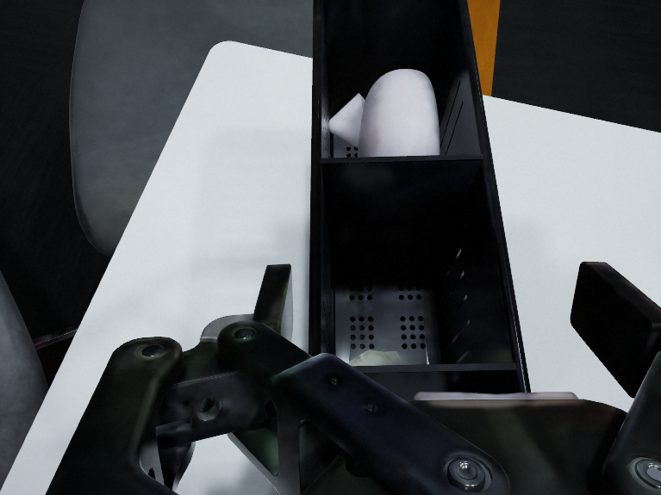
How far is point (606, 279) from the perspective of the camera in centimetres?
14.1

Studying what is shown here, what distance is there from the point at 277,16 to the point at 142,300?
54.5 centimetres

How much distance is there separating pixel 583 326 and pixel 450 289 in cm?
8.1

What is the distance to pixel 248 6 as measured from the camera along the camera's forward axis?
27.65 inches

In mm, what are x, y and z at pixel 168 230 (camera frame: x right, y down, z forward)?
(-91, -10, 291)

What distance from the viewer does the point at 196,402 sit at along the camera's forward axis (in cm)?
10.8

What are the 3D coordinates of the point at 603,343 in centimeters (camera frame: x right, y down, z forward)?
(7.4, 2.6, 14.1)

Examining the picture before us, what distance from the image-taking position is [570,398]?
9.7 cm

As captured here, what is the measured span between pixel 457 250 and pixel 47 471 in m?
0.21

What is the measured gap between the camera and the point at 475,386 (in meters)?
0.17

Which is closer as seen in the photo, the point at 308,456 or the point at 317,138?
the point at 308,456

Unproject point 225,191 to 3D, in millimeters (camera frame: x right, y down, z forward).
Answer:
(-61, -32, 301)

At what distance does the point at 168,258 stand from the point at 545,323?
0.667 ft

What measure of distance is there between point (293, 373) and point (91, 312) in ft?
0.71

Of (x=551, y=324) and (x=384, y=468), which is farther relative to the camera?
(x=551, y=324)

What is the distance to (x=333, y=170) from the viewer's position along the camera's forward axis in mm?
183

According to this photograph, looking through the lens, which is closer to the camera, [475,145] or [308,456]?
[308,456]

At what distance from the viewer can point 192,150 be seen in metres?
0.31

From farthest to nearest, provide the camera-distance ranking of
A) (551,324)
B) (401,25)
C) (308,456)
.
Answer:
(551,324) > (401,25) > (308,456)

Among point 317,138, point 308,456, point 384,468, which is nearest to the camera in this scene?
point 384,468

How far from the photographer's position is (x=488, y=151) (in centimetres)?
17.7

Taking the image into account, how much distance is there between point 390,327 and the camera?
25.1 cm

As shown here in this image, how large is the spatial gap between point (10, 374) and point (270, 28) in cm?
51.3
